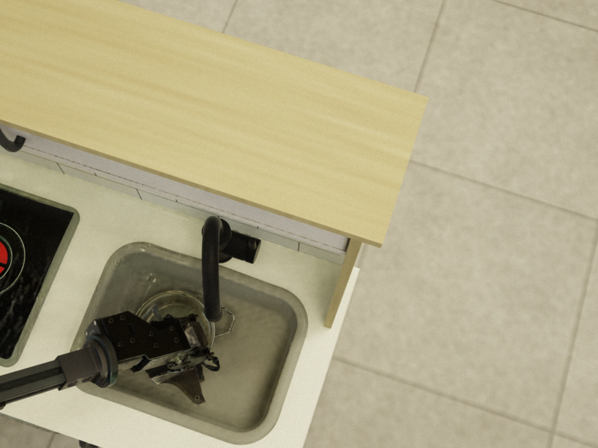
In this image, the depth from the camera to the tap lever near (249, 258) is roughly 0.87 meters.
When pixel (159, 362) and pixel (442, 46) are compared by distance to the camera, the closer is pixel (159, 362).
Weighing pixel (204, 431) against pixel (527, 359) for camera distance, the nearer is pixel (204, 431).
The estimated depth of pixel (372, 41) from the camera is 1.79 meters.
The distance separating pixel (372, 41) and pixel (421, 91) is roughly 0.17 meters.
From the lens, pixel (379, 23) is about 1.80 meters away.
